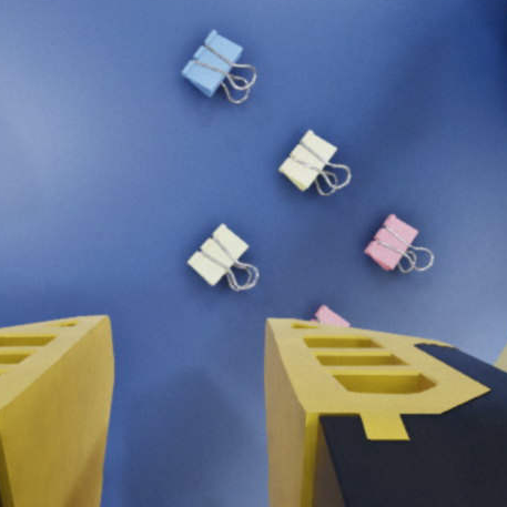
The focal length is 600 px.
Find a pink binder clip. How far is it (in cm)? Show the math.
Pixel: (393, 236)
Opposite edges: (377, 233), (427, 268)
Apparent size = √((427 − 377)² + (268 − 233)²) = 61 px
Actual size ≈ 1.8 cm
Distance from the camera = focal length × actual size ÷ apparent size = 600 × 1.8 ÷ 61 = 17.7 cm
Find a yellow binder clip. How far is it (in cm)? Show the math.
Pixel: (214, 262)
Opposite edges: (205, 243), (252, 286)
Apparent size = √((252 − 205)² + (286 − 243)²) = 64 px
Actual size ≈ 1.8 cm
Distance from the camera = focal length × actual size ÷ apparent size = 600 × 1.8 ÷ 64 = 16.9 cm
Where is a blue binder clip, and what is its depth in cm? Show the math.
Pixel: (212, 59)
Opposite edges: (196, 51), (249, 90)
Apparent size = √((249 − 196)² + (90 − 51)²) = 66 px
Actual size ≈ 1.8 cm
Distance from the camera = focal length × actual size ÷ apparent size = 600 × 1.8 ÷ 66 = 16.4 cm
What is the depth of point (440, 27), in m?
0.189
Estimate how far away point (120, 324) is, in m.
0.162
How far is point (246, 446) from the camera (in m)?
0.180
